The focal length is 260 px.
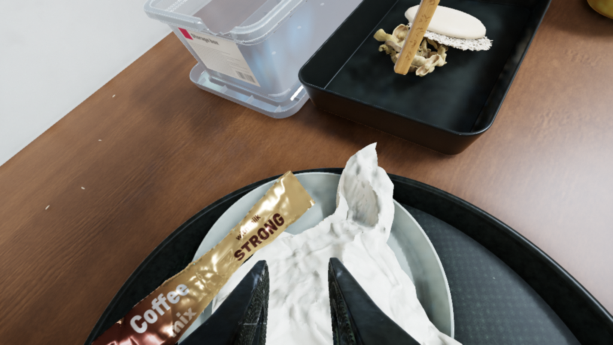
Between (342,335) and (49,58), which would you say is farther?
(49,58)

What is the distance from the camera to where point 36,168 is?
1.143ft

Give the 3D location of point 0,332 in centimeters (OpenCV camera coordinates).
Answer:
(-27.7, 14.5, 23.7)

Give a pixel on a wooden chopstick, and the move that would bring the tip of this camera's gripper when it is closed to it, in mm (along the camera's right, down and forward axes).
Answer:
(402, 67), offset (54, -92, 43)

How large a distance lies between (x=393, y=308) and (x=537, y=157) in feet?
0.610

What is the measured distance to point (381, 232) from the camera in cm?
17.9

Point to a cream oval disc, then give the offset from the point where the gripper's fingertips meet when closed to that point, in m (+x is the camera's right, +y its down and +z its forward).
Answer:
(471, 30), offset (0.175, -0.185, 0.177)

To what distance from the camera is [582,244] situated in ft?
0.601

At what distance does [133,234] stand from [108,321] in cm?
8.4

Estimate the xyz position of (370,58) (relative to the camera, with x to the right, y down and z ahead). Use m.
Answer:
(0.080, -0.141, 0.323)

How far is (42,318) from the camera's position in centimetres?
23.6

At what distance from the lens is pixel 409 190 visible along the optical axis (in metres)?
0.209

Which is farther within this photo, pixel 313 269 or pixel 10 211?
pixel 10 211

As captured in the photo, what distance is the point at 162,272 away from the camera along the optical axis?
22.5 cm

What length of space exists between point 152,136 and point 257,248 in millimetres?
237

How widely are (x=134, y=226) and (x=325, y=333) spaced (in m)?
0.226

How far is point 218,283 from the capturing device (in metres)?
0.176

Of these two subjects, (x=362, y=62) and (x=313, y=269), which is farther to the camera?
(x=362, y=62)

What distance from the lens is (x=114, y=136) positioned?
0.350m
